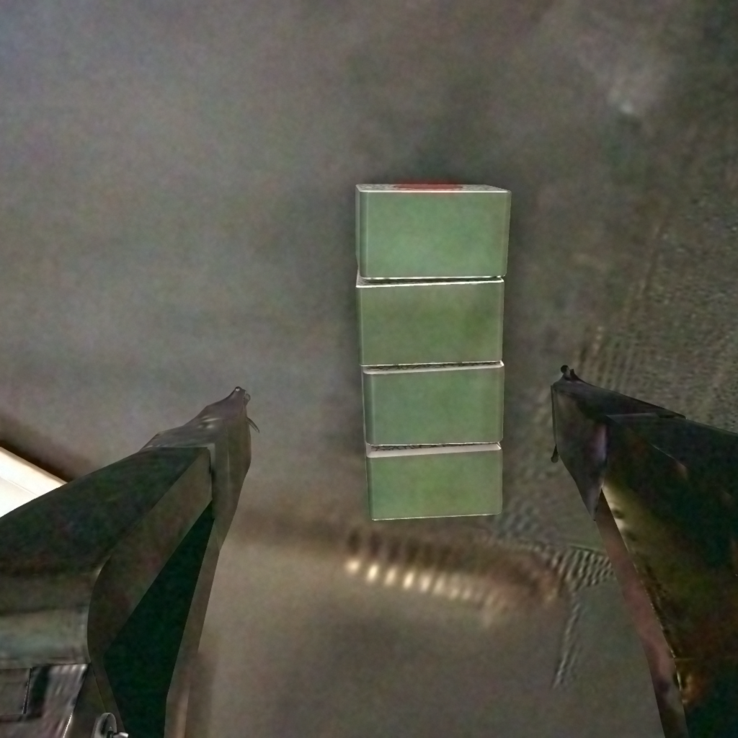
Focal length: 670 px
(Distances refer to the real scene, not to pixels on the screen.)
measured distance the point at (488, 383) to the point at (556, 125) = 0.078 metres.
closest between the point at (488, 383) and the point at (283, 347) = The point at (488, 383).
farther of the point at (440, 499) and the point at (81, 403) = The point at (81, 403).
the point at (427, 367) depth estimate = 0.176 metres.
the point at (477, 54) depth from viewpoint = 0.185 metres.
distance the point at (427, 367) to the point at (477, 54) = 0.088 metres.
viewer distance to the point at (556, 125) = 0.191 metres.
